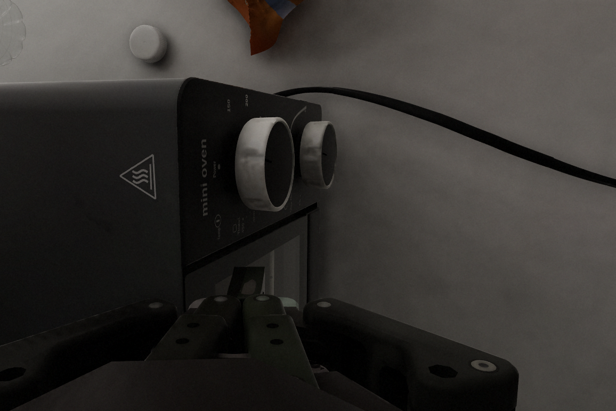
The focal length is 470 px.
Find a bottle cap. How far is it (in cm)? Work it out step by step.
Pixel: (150, 39)
Edge pixels: (130, 37), (166, 50)
Apparent size = √((166 - 130)² + (50 - 37)²) = 38 px
Real size ≈ 2.8 cm
Depth = focal length · real size / apparent size = 470 · 2.8 / 38 = 34.6 cm
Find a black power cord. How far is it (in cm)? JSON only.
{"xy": [411, 110], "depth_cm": 29.1}
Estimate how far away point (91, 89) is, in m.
0.17
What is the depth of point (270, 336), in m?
0.11
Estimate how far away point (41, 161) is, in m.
0.18
